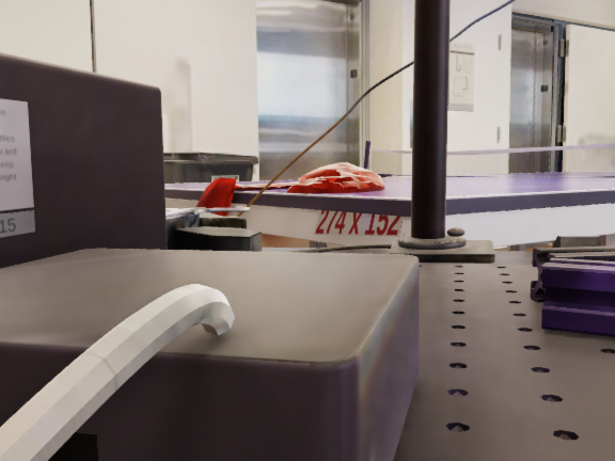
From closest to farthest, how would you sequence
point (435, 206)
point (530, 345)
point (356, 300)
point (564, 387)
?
1. point (356, 300)
2. point (564, 387)
3. point (530, 345)
4. point (435, 206)

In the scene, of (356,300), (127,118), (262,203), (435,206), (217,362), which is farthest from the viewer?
(262,203)

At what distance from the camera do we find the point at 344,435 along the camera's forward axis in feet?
0.321

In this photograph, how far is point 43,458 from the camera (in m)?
0.065

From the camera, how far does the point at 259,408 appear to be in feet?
0.323

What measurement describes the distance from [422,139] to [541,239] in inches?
25.93

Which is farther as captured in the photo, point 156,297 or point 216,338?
point 156,297

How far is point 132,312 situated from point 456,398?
3.93 inches

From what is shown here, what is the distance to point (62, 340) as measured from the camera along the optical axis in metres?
0.110

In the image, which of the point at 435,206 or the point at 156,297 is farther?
the point at 435,206

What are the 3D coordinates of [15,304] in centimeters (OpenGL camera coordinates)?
(-6.1, -1.6, -13.9)

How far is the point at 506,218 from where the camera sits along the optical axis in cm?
106.8

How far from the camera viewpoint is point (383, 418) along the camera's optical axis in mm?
128

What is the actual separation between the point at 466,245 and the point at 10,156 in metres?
0.408

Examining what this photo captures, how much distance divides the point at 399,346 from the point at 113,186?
14.3 cm

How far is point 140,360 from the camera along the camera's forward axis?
0.253 feet

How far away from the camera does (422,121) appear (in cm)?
53.5

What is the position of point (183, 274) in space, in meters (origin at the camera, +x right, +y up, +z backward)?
(-0.032, -0.012, -0.172)

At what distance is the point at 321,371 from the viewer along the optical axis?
0.313ft

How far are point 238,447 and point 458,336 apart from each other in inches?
6.54

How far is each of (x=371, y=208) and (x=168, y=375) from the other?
3.099ft

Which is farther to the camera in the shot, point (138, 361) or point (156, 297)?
point (156, 297)

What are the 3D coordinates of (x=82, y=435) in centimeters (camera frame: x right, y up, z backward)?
(-3.6, -3.3, -10.7)
